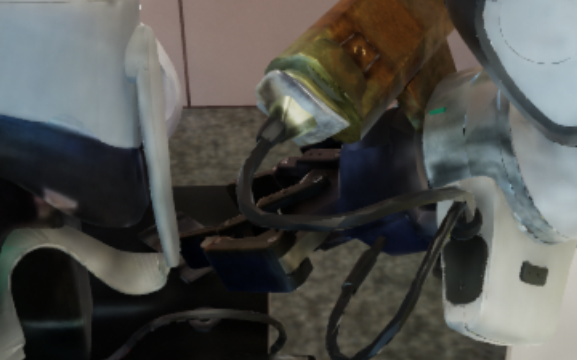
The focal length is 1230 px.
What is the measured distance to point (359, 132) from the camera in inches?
20.38

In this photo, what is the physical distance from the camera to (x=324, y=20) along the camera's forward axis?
53.5cm

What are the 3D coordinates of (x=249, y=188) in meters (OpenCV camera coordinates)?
(-0.015, 0.003, 0.460)

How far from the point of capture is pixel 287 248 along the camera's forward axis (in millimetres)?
589

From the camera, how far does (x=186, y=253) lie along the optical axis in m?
0.674

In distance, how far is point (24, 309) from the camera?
0.614 m

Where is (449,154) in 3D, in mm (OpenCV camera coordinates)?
(71, -11, 541)

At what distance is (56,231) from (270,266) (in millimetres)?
102

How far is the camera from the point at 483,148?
529 millimetres

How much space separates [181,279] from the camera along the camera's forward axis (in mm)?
709

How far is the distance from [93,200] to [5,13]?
0.295 ft

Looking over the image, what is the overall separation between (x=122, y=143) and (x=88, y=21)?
0.193ft

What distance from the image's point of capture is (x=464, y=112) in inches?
21.33

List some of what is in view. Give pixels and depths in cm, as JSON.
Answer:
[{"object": "grey cord", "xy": [199, 314], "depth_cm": 65.5}, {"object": "headset", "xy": [29, 84], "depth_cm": 53.0}]
